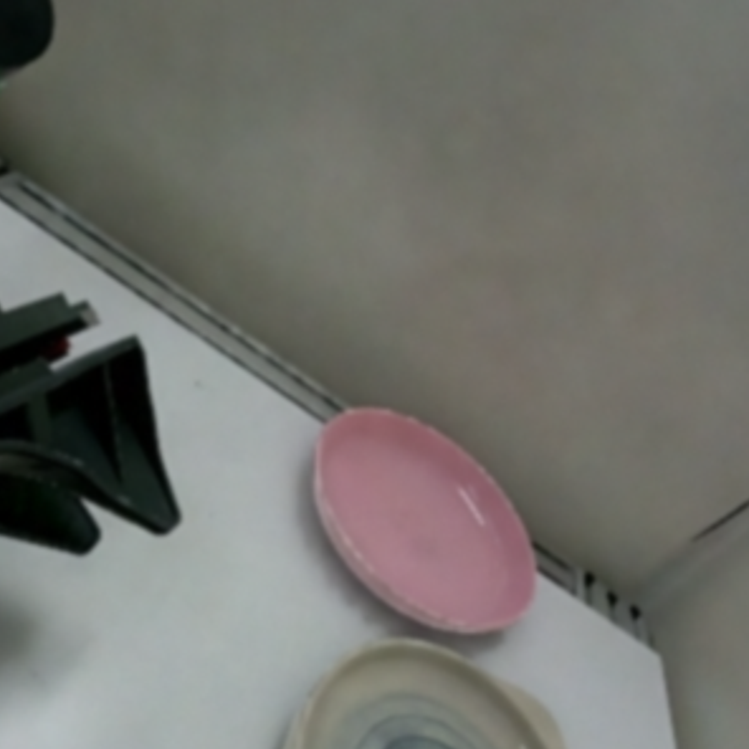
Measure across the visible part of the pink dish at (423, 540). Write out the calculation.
Real size ≈ 19.8 cm
Opposite edges: (324, 426), (518, 621)
Size in the image = √((518 − 324)² + (621 − 426)²) = 275 px
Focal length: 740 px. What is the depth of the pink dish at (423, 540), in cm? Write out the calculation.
Distance = focal length × real size / size in the image = 740 × 19.8 / 275 = 53.3 cm
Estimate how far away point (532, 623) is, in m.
0.58
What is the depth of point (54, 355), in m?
0.28
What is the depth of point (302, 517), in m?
0.50
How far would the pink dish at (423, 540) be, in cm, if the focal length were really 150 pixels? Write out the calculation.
Distance = focal length × real size / size in the image = 150 × 19.8 / 275 = 10.8 cm
